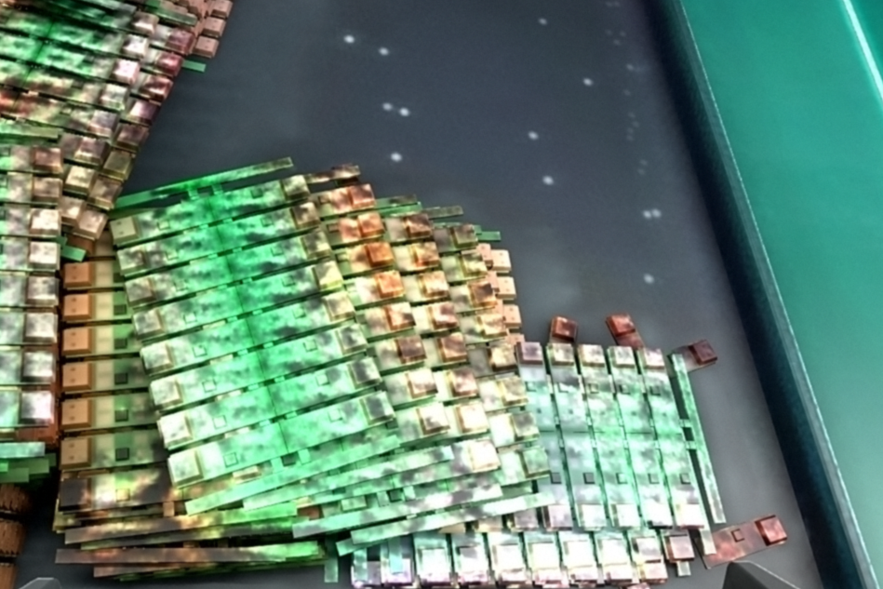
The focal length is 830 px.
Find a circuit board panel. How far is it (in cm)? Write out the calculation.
Location: (254, 261)
Edges: (142, 361), (348, 293)
Apparent size = sqrt((348 - 142)^2 + (361 - 293)^2) = 217 px
Real size: about 6.5 cm
Depth = focal length * real size / apparent size = 830 * 6.5 / 217 = 24.9 cm
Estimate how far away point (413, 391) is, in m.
0.249
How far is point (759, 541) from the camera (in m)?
0.278
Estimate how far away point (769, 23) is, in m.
0.414
